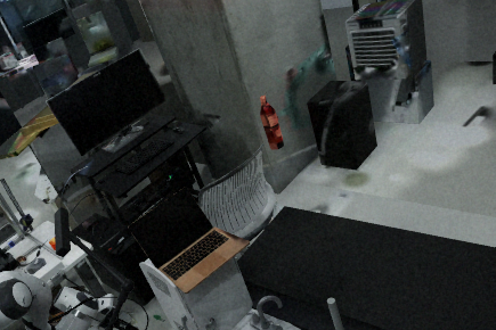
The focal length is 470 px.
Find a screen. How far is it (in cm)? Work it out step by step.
Pixel: (88, 102)
Edges: (92, 74), (131, 141)
Apparent size = sqrt((131 - 92)**2 + (141 - 74)**2) = 78 px
Actual size ~ 52.5 cm
Distance from the camera = focal length * actual size / apparent size = 470 * 52.5 / 78 = 316.3 cm
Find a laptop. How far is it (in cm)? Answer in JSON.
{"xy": [176, 255], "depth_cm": 188.8}
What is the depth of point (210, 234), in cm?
192.5
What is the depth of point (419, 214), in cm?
284.5
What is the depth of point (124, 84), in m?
3.222
